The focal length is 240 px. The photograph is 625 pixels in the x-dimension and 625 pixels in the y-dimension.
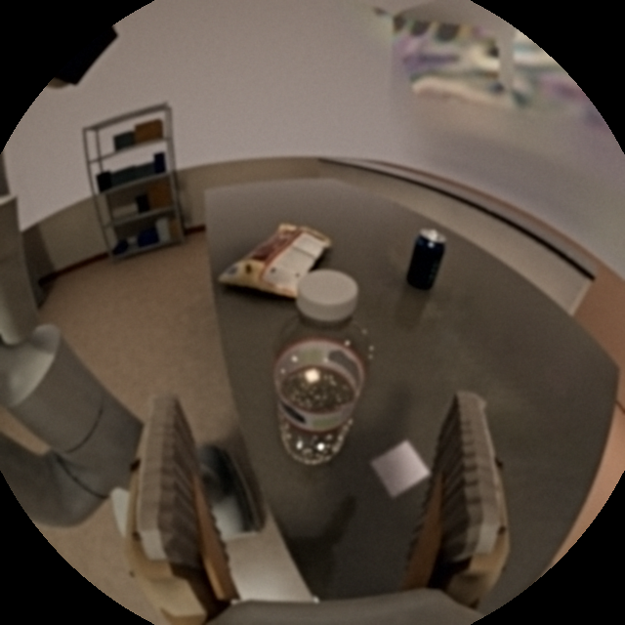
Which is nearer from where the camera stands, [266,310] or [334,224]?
[266,310]

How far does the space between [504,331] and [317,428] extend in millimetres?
467

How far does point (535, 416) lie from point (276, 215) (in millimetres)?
944

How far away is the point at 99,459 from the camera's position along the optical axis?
0.637 ft

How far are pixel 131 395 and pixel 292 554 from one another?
1.433 meters

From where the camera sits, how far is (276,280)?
17.18 inches

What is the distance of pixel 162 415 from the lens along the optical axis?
0.247 feet

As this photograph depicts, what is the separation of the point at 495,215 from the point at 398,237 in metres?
0.934

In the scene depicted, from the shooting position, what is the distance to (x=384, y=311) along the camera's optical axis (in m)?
0.428

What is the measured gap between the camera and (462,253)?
68.5 cm

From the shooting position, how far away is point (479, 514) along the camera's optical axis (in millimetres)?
33

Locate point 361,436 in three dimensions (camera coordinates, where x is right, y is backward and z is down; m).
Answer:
(0.057, -0.249, 0.142)

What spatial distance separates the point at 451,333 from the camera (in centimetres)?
38.6

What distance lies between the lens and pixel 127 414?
28.3cm

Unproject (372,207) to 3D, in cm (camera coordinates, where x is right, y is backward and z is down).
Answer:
(27.7, -101.6, -48.4)

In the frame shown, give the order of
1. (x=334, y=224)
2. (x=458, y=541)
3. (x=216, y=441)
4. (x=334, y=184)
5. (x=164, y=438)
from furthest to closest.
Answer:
1. (x=334, y=184)
2. (x=216, y=441)
3. (x=334, y=224)
4. (x=164, y=438)
5. (x=458, y=541)

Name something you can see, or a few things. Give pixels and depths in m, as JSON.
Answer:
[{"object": "dark blue soda can", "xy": [430, 243], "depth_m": 0.415}, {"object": "chip bag", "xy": [263, 270], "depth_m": 0.439}, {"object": "water bottle", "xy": [325, 369], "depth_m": 0.116}]

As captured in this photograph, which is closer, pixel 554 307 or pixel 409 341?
pixel 409 341
